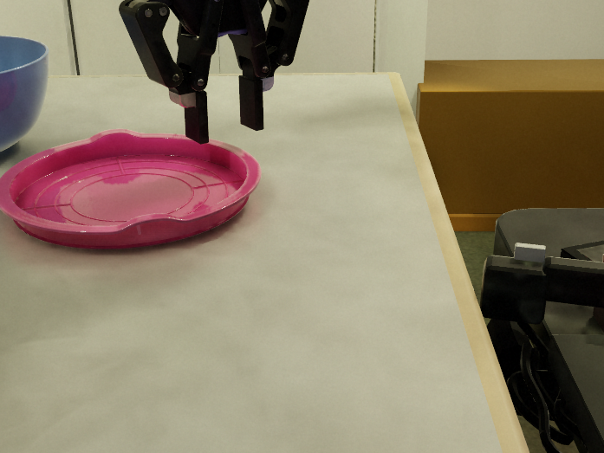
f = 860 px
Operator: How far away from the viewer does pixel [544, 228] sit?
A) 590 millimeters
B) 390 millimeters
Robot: A) 590 millimeters
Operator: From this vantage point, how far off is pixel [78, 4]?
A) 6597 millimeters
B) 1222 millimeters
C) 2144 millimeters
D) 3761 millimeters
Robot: C) 2144 millimeters
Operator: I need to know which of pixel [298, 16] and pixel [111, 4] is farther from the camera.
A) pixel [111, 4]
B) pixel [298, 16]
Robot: A) pixel [111, 4]
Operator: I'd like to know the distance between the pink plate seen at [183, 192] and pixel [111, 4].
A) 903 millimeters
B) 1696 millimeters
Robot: B) 1696 millimeters
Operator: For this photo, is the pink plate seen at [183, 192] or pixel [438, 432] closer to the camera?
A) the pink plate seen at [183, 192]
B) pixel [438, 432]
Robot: B) pixel [438, 432]
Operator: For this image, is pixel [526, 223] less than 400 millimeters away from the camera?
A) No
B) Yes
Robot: A) No
